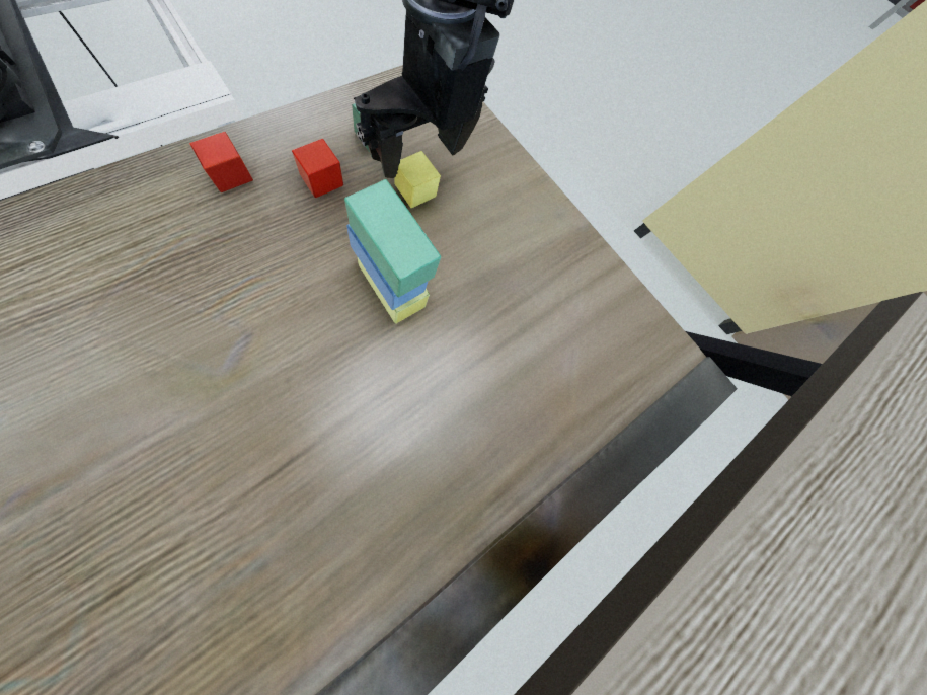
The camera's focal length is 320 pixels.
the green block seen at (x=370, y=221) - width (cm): 3.7
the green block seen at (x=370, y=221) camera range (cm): 18.5
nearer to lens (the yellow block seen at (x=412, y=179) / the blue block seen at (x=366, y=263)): blue block
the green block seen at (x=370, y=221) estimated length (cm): 6.6
